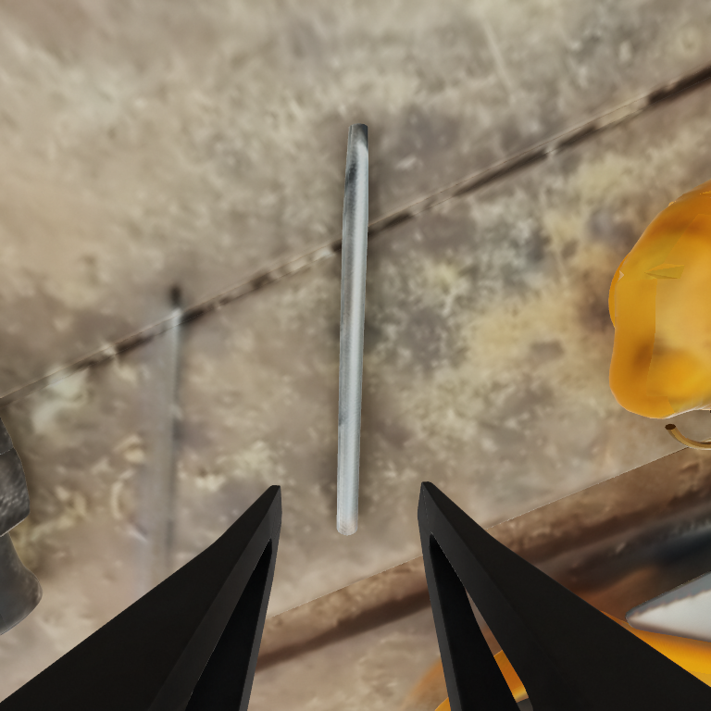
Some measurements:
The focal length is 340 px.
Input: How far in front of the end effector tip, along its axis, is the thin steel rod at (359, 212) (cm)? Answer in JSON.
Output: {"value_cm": 3.2}
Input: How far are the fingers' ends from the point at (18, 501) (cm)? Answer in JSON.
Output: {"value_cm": 12.5}
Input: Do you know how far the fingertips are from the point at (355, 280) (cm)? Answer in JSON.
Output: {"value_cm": 7.1}
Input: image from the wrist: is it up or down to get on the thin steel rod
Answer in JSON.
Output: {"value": "up"}
